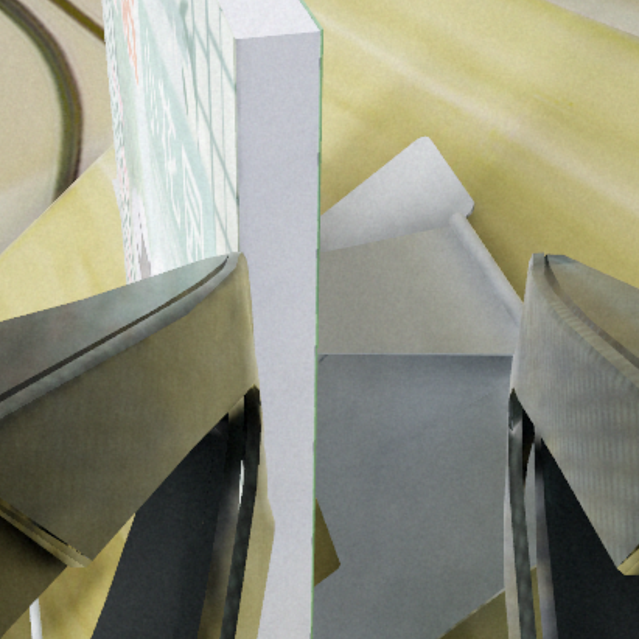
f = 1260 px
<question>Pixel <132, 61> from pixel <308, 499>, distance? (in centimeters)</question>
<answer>12.5</answer>
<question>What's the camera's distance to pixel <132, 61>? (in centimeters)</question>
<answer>27.5</answer>
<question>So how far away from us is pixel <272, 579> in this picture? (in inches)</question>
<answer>7.8</answer>
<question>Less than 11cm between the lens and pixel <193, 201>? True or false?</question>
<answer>false</answer>
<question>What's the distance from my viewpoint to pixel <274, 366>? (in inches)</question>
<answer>6.8</answer>
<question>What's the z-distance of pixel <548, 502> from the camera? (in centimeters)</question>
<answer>9.0</answer>
